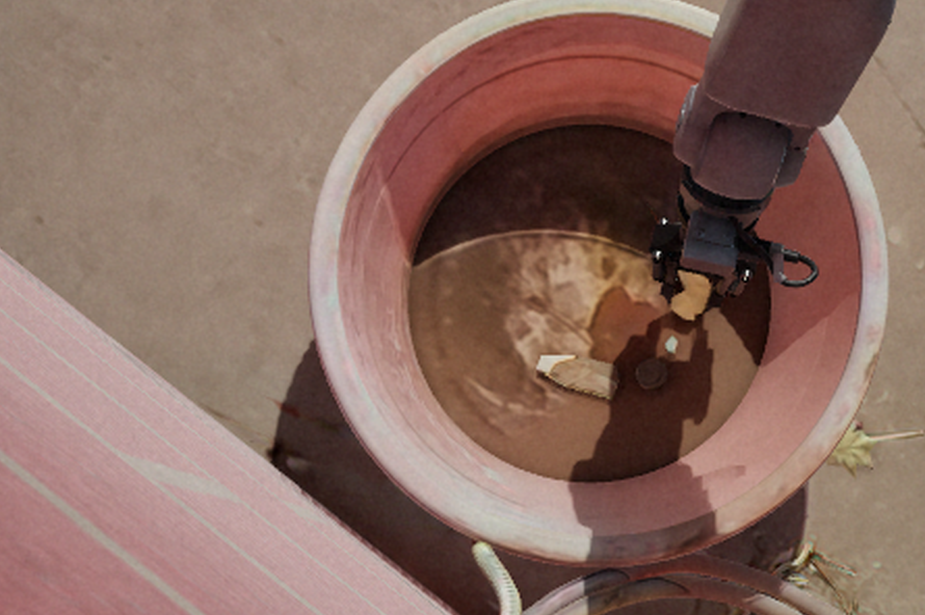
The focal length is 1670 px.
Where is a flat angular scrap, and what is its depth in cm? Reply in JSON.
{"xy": [574, 368], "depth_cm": 150.3}
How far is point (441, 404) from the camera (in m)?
1.50
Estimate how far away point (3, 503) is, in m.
0.38
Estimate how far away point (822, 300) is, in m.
1.44
